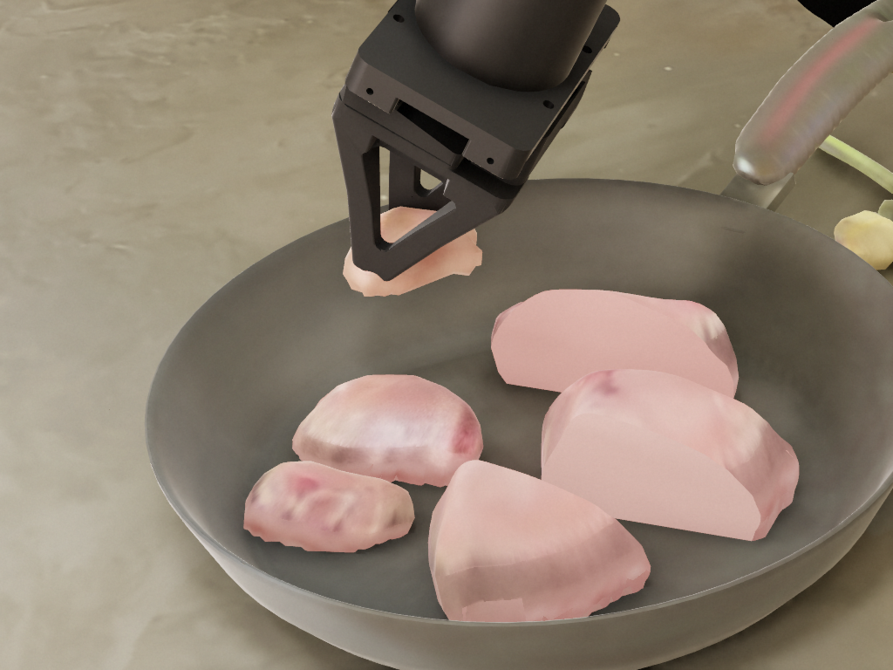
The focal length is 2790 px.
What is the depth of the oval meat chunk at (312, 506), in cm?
97.6
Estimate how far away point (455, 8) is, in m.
0.904
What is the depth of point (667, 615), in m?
0.851
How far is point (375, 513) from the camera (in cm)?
94.8
